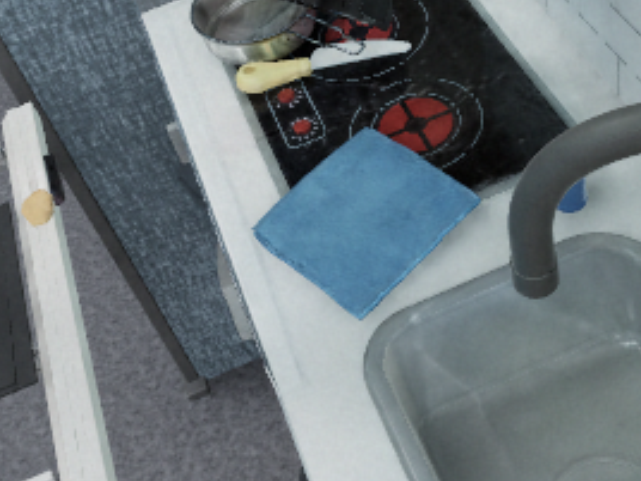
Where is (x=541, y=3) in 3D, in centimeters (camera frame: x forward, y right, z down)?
(74.0, 16.3, -17.4)

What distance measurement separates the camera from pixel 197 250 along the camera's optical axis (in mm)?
1194

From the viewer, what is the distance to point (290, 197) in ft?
2.186

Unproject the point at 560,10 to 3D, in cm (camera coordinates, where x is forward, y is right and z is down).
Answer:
(70.9, 16.9, -16.2)

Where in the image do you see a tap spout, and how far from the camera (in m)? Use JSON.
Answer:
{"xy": [541, 276], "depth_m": 0.495}

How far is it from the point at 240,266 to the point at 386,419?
0.151 m

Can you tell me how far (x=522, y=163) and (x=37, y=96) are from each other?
519 mm

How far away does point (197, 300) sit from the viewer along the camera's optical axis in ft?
4.125

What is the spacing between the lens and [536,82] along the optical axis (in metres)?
0.692

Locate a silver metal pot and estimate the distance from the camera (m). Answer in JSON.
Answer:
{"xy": [228, 25], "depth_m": 0.804}

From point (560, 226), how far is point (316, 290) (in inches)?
6.03

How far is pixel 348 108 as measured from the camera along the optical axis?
2.351ft

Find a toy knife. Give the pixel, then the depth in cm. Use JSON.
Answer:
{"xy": [249, 75], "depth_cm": 73.9}

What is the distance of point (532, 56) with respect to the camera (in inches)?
28.14

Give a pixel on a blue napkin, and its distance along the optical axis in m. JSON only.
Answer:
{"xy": [355, 264], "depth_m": 0.624}

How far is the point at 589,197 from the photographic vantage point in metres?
0.629

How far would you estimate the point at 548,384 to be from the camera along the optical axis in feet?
2.068
